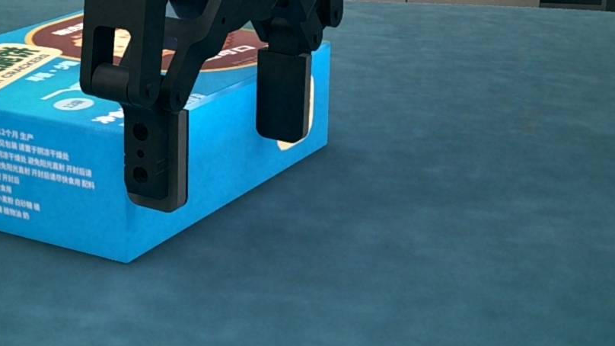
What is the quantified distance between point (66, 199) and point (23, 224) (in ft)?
0.084

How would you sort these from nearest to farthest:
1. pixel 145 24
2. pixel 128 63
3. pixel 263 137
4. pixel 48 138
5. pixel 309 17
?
pixel 145 24
pixel 128 63
pixel 48 138
pixel 309 17
pixel 263 137

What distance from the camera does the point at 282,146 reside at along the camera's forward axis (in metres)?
0.554

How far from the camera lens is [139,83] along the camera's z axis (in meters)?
0.405

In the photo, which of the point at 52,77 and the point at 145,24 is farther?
the point at 52,77

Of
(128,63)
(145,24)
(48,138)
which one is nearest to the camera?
(145,24)

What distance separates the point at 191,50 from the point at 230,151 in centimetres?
9.2

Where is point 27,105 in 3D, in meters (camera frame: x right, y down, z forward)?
(-0.106, -0.025, 0.474)

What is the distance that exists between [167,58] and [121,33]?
0.050 m

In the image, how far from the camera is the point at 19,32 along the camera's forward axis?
582 mm

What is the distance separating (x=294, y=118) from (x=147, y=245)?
8.8cm

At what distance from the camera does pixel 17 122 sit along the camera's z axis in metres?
0.466

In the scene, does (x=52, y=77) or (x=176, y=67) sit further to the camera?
(x=52, y=77)

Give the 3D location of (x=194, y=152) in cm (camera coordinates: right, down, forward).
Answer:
(-4.4, -0.8, 49.0)

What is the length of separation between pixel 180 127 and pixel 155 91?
0.087ft

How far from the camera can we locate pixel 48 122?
45.9 cm

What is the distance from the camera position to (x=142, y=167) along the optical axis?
1.432 ft

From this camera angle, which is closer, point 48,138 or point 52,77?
point 48,138

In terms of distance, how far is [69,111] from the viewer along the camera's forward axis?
0.467 meters

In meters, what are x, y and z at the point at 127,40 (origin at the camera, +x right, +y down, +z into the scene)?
(-0.082, -0.060, 0.571)

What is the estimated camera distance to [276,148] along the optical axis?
0.550m

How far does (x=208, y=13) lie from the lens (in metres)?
0.430

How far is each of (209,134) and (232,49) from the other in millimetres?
75
